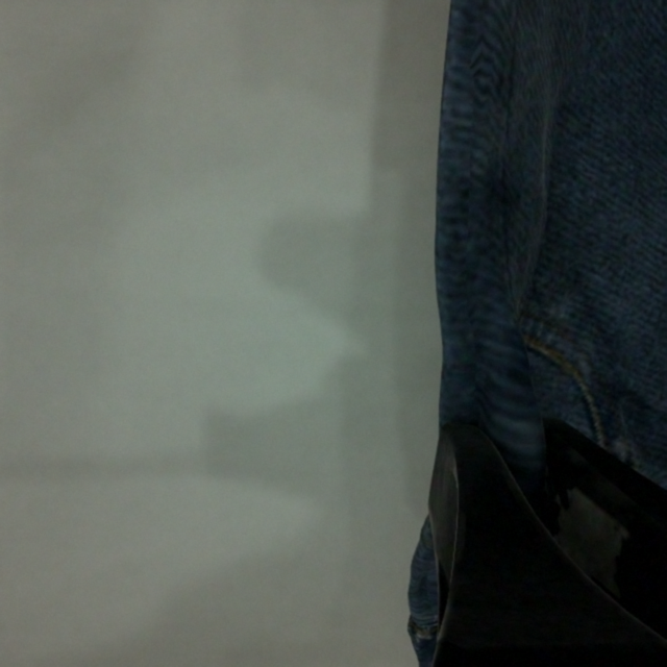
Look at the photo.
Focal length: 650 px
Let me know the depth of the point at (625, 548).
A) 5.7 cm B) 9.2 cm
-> B
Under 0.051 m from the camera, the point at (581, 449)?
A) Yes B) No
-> B
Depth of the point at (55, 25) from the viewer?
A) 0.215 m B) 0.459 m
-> A
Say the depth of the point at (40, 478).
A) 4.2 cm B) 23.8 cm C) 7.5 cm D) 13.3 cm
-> B
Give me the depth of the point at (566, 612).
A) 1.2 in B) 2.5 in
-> B
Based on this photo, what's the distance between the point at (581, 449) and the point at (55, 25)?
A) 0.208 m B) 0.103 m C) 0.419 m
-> A
